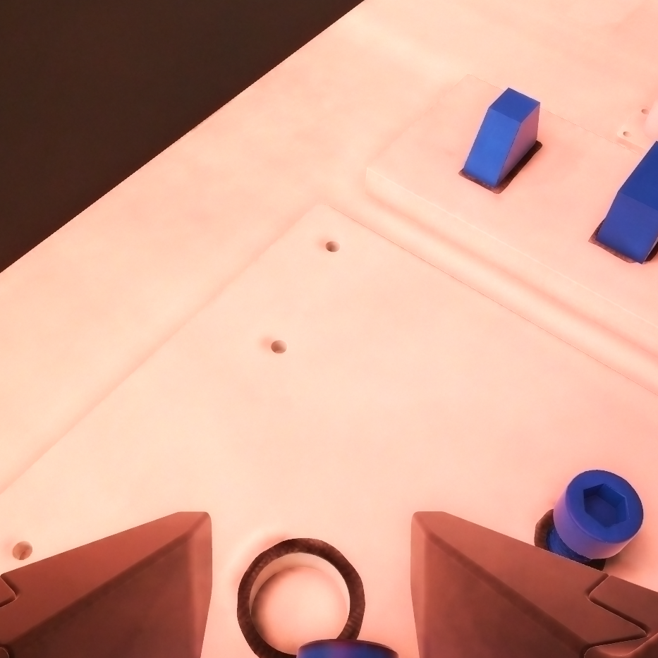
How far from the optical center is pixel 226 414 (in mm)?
153

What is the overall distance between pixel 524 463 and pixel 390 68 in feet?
0.439

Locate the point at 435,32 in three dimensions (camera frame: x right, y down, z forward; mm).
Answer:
(33, -93, 243)

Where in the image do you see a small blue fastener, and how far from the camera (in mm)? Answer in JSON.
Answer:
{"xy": [597, 532], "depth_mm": 124}

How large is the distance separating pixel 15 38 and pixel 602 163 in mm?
181

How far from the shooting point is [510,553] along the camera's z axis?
0.073m

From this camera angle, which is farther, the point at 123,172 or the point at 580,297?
the point at 123,172

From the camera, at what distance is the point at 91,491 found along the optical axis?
14.3cm

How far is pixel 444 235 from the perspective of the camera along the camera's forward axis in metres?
0.193

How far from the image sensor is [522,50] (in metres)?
0.240

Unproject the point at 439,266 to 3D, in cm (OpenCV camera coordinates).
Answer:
(2.7, -1.5, 18.9)

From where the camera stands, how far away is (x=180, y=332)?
0.538ft

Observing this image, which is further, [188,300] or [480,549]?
[188,300]

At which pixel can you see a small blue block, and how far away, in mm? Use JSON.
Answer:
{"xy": [498, 139], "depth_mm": 186}

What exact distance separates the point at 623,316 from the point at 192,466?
0.325 feet

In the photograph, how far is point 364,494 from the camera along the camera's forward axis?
0.475 feet

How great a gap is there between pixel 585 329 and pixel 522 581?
12.6cm

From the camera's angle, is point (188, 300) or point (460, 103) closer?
point (188, 300)

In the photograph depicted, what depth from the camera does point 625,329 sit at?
17.6 centimetres
